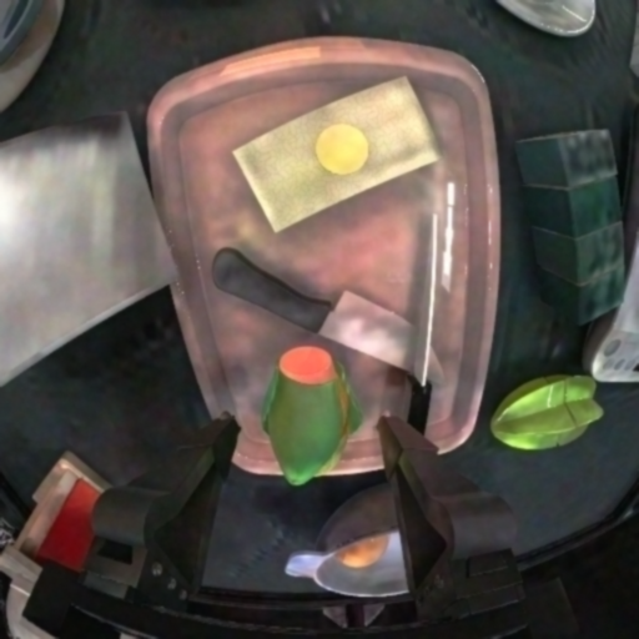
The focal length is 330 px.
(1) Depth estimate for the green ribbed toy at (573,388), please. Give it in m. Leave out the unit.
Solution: 0.151
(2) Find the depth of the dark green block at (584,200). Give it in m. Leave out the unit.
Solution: 0.099
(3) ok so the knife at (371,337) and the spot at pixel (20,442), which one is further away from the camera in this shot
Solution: spot at pixel (20,442)
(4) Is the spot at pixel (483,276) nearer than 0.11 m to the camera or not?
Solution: nope
